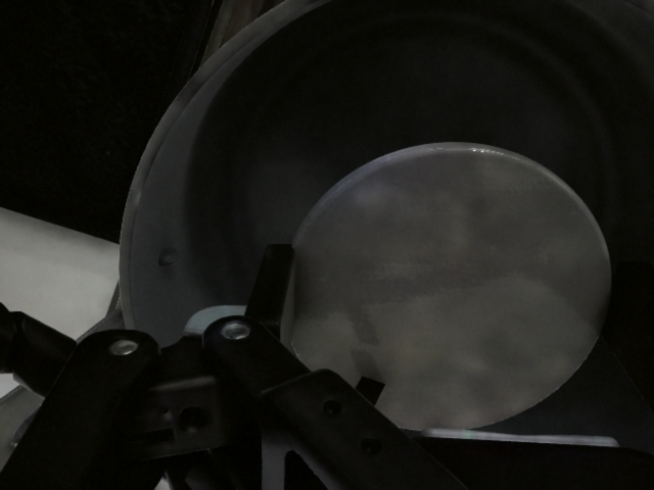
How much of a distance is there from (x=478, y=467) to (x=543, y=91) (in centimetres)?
16.4

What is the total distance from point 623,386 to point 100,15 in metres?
0.23

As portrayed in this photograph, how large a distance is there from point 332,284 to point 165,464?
0.06 meters

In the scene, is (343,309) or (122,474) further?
(343,309)

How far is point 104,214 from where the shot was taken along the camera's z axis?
0.26 metres

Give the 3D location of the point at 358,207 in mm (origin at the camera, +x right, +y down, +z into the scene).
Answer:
(7, -9, 144)

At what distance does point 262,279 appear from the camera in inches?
5.36

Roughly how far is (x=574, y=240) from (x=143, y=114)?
0.576 feet

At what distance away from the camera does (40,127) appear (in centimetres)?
25.8

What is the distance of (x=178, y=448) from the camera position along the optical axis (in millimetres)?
113

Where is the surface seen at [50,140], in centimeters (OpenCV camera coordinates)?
(-11.4, -4.3, 26.0)

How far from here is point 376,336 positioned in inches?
6.17

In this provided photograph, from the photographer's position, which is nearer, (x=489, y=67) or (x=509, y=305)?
(x=509, y=305)

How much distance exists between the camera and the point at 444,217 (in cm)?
14.3

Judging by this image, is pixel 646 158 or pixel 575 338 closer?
pixel 575 338

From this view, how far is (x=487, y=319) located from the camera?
0.503 ft

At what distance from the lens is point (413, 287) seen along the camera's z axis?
5.91 inches
